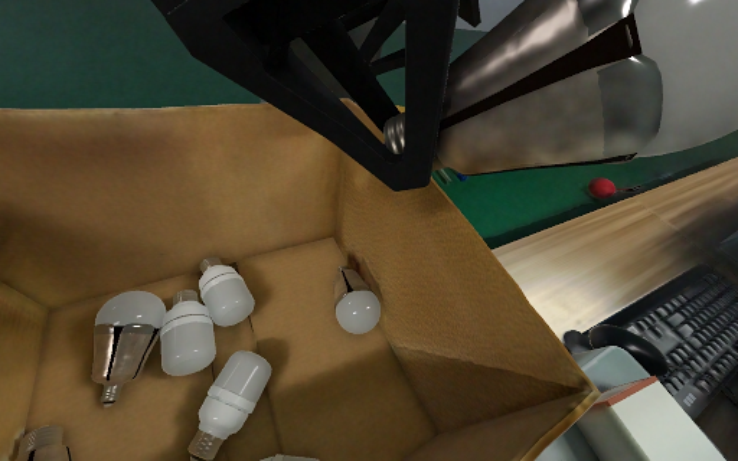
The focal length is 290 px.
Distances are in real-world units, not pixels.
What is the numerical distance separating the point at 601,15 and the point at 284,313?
391 millimetres

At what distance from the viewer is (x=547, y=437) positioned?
0.419 feet

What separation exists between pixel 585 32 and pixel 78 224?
0.387 metres

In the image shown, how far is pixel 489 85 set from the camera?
0.078 m

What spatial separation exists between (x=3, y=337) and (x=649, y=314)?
0.857m

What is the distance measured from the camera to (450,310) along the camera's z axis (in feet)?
0.807

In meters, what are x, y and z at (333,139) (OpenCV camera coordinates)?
(-0.011, -0.030, 0.093)

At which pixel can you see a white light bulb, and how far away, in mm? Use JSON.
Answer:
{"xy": [227, 392], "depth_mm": 275}

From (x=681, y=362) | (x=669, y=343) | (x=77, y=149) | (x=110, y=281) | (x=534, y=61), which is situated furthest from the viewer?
(x=669, y=343)

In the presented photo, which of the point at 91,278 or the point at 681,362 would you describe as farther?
the point at 681,362

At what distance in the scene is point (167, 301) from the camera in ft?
1.189

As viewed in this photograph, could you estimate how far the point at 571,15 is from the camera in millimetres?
64

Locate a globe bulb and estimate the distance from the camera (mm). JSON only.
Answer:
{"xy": [363, 306], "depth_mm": 349}

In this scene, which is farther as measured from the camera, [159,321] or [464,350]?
[159,321]

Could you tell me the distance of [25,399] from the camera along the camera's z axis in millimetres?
274

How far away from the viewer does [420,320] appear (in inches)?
11.73

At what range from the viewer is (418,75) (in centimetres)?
6.8

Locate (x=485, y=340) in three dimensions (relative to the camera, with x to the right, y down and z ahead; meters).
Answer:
(0.086, 0.082, 0.213)

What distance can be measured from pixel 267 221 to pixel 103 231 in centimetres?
16.2

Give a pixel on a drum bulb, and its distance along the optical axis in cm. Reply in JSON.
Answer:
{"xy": [186, 346], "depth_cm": 29.1}
